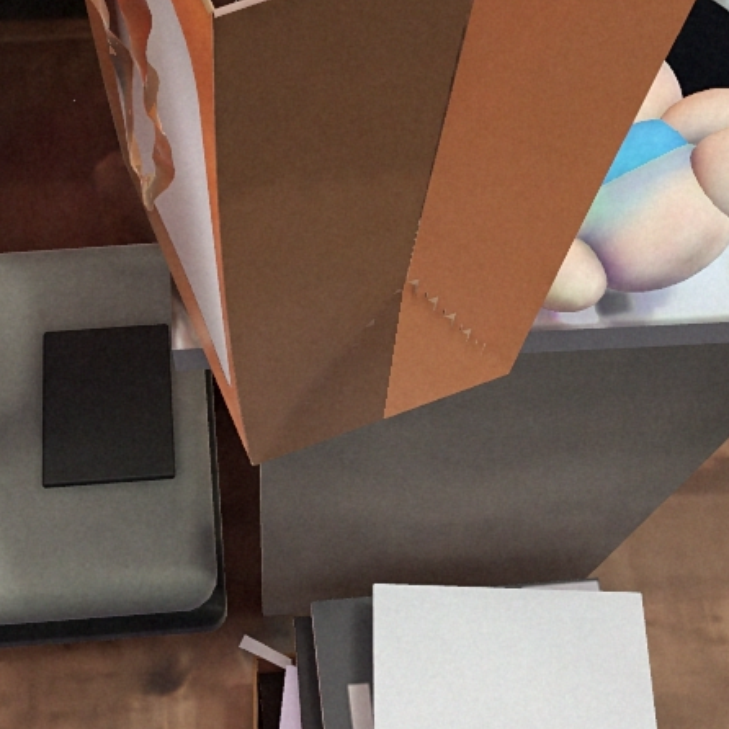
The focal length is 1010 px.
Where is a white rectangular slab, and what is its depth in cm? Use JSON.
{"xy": [590, 644], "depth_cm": 97.0}
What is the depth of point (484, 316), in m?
0.484
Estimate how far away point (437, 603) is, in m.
0.986
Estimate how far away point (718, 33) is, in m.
0.649
